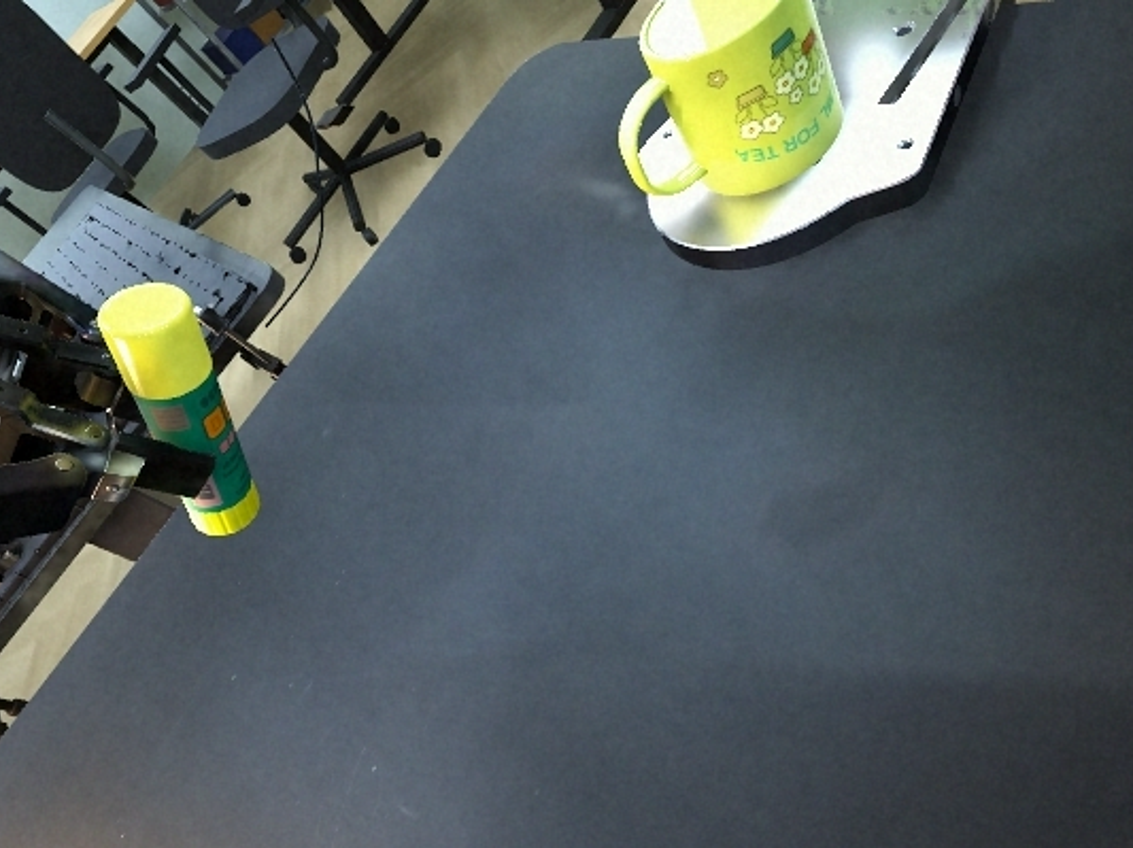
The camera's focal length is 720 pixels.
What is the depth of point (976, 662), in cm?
26.7
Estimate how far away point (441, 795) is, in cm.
36.1
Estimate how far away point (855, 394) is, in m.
0.346
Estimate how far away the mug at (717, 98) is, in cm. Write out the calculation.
Actual size ≈ 11.5 cm
Opposite edges: (631, 98), (839, 98)
Size in pixels = 839 − 631 = 208 px
Distance from the camera = focal length × actual size / size in pixels = 720 × 11.5 / 208 = 39.8 cm
